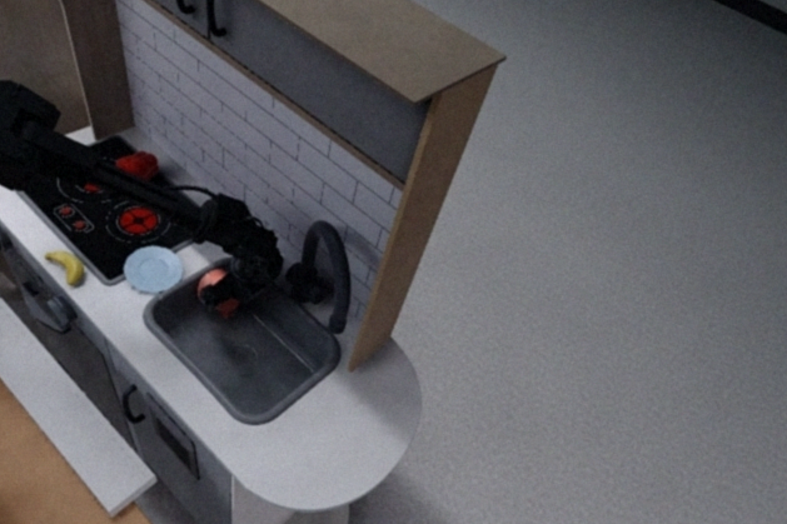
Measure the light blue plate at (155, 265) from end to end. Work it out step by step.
Real size ~ 7.9 cm
Edges: (124, 269), (183, 269)
Size in the image = 183 - 124 = 59 px
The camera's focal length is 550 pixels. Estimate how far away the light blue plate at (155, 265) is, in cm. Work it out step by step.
Depth = focal length * real size / size in the image = 550 * 7.9 / 59 = 73.6 cm
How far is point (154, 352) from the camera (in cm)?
70.5
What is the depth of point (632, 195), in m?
2.090
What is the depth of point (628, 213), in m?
2.017
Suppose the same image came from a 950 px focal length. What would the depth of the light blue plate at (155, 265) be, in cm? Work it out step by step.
Depth = focal length * real size / size in the image = 950 * 7.9 / 59 = 127.2 cm
